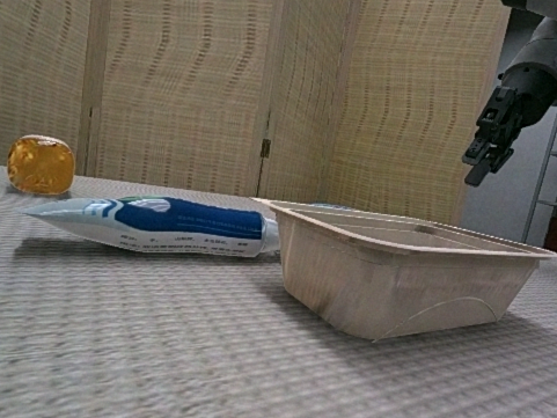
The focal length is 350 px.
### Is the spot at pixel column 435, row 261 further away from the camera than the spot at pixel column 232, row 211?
no

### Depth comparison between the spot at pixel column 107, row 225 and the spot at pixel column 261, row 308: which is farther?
spot at pixel column 107, row 225

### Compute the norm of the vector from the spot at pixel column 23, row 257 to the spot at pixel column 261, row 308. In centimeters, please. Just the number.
14.3

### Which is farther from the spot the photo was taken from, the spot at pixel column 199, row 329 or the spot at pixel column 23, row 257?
spot at pixel column 23, row 257

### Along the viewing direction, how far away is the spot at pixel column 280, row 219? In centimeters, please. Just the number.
21.7

